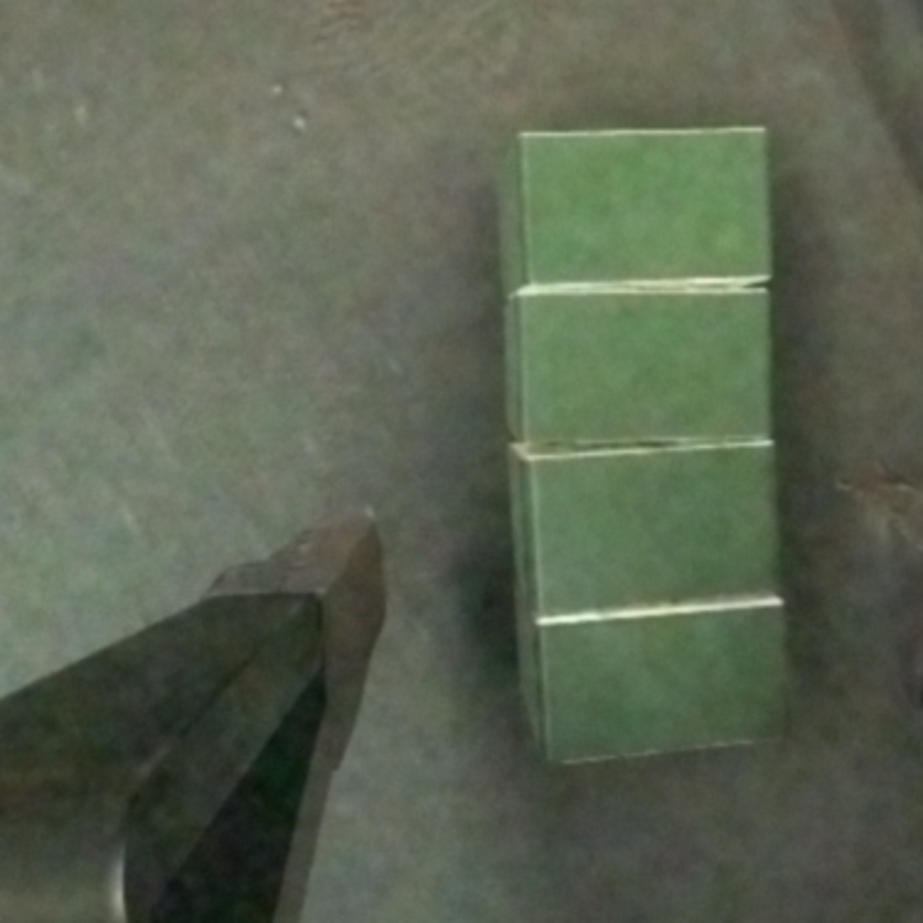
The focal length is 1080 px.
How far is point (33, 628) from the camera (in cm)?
17.8
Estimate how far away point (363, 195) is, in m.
0.180
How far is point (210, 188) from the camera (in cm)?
17.6
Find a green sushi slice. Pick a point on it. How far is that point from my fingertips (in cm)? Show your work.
Where the fingertips would meet: at (608, 521), depth ~ 15.5 cm
Green sushi slice: at (604, 377), depth ~ 14.9 cm
Forward = object depth - fingertip depth = 14.9 - 15.5 = -0.6 cm
Right of the fingertips ~ -0.1 cm
Down from the fingertips ~ -2.0 cm
Straight-line distance = sqrt(forward**2 + right**2 + down**2) = sqrt((-0.6)**2 + (-0.1)**2 + (-2.0)**2) = 2.1 cm
